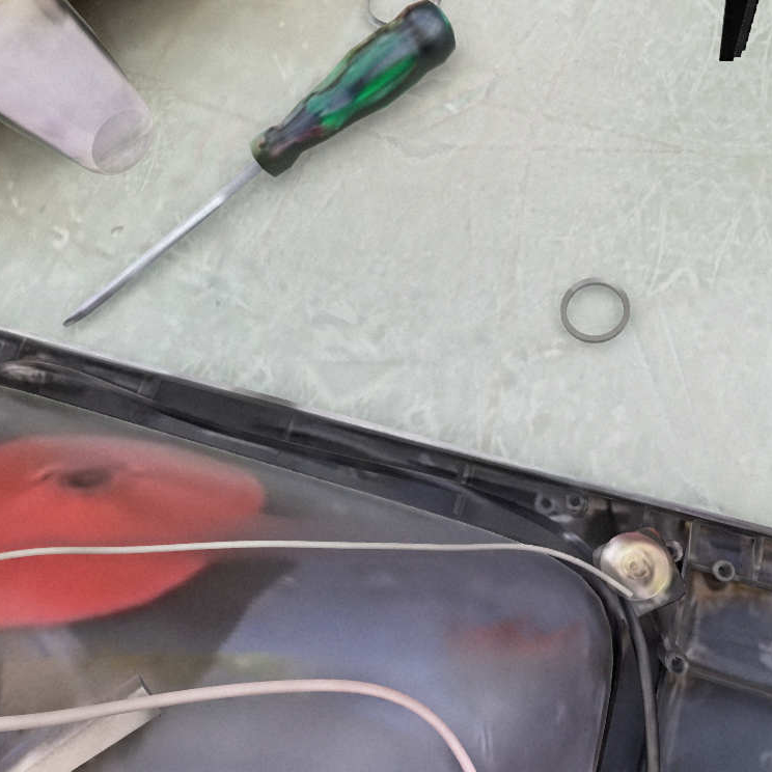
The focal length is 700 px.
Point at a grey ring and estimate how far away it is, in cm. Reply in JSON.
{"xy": [582, 282], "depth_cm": 31.4}
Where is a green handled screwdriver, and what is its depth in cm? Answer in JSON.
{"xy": [387, 75], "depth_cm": 34.5}
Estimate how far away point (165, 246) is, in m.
0.37
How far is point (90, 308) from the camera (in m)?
0.37
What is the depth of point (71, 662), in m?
0.16
